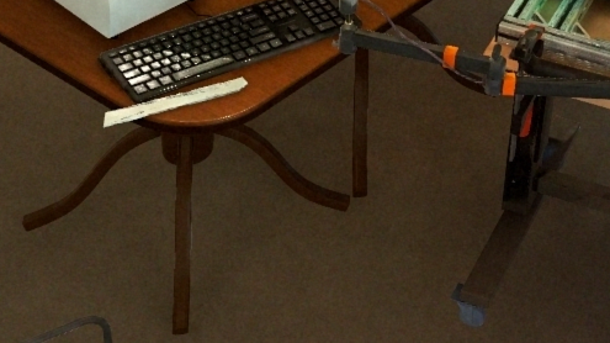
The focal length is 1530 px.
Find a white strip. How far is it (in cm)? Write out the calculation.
Pixel: (168, 103)
Edge pixels: (104, 119), (247, 82)
Apparent size = √((247 − 104)² + (119 − 82)²) = 148 px
Real size ≈ 24.9 cm
Depth = focal length × real size ÷ apparent size = 1530 × 24.9 ÷ 148 = 257.4 cm
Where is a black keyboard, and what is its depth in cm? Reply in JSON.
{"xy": [287, 20], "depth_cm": 268.7}
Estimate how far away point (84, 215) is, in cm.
344.2
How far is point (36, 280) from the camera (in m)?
3.271
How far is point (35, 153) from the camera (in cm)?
360.5
